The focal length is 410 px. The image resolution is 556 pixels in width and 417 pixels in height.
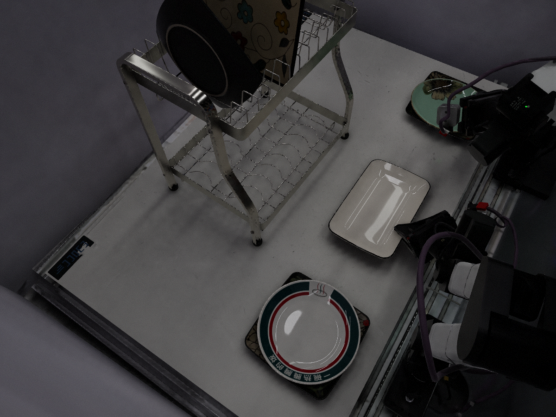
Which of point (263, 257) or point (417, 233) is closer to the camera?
point (417, 233)

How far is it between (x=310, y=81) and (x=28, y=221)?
0.811 metres

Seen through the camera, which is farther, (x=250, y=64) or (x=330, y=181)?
(x=330, y=181)

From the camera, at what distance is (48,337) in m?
0.592

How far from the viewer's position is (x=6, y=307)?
62.2 cm

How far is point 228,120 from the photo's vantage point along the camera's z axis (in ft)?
3.735

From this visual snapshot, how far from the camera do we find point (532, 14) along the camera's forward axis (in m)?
1.064

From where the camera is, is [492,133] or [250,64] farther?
[492,133]

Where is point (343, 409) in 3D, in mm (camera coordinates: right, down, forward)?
(124, 380, 779)

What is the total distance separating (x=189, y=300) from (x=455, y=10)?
1.065 metres

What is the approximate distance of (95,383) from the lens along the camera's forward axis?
0.487 m

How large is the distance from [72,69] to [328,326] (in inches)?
27.86

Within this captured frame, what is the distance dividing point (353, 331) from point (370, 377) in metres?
0.097

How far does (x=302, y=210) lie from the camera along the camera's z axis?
39.11 inches

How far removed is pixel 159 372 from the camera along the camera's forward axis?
2.831ft

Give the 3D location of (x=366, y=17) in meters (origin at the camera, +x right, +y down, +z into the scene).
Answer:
(0.288, -0.623, 1.348)

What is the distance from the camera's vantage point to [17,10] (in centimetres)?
64.8
